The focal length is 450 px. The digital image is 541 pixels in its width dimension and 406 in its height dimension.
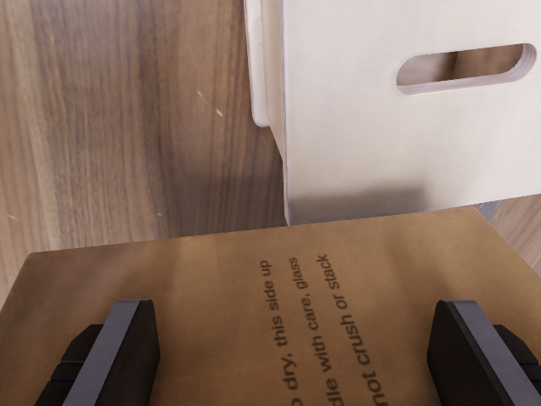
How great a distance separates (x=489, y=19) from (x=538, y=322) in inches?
4.48

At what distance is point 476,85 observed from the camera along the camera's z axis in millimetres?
190

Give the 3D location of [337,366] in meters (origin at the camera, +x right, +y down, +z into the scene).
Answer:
(0.016, 0.038, 0.105)

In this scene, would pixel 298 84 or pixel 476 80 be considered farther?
pixel 476 80

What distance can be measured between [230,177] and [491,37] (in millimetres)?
199

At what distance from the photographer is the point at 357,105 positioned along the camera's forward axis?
7.22 inches

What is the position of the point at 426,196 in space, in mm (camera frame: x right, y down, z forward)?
(77, -3, 223)

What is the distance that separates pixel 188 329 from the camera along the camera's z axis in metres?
0.11

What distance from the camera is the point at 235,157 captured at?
321mm

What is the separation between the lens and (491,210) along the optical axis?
1.331 feet

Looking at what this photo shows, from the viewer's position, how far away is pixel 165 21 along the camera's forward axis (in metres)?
0.26

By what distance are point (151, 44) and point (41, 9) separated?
0.06 metres

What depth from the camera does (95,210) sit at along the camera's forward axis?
32.7 cm

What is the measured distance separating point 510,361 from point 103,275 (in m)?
0.10

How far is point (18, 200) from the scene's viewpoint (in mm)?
311

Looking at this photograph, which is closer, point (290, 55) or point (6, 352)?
point (6, 352)

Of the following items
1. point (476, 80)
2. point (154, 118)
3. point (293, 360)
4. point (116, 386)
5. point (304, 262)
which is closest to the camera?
point (116, 386)

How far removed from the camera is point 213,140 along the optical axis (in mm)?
309

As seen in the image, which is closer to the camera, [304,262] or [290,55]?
[304,262]

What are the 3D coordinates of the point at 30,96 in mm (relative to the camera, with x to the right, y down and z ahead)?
(-141, -63, 268)

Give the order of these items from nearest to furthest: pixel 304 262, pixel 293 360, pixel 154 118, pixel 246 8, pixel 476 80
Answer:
pixel 293 360
pixel 304 262
pixel 476 80
pixel 246 8
pixel 154 118

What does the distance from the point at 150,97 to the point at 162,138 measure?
0.03 meters

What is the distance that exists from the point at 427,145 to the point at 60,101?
0.21 m
